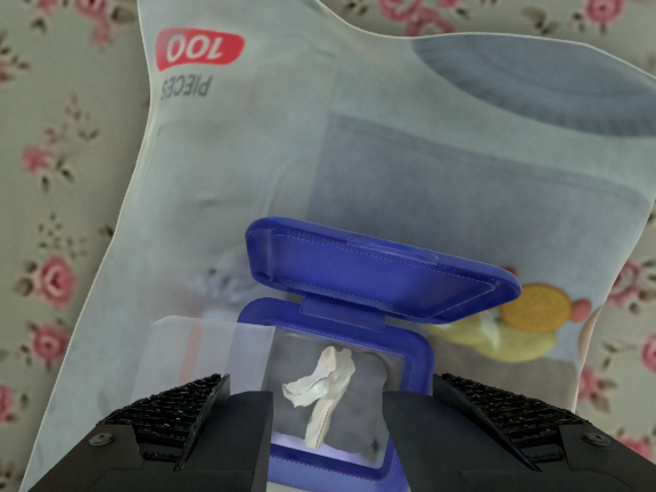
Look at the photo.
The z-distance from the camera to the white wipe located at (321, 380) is 15.2 cm.
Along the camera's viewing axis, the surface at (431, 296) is 13.1 cm out.
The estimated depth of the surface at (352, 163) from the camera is 13.4 cm.
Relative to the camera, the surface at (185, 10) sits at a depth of 14.1 cm.
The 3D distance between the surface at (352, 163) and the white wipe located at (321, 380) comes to 7.7 cm.
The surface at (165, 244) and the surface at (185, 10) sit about 8.0 cm from each other.
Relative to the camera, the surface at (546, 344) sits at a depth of 14.6 cm.
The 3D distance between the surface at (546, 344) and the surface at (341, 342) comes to 6.8 cm.
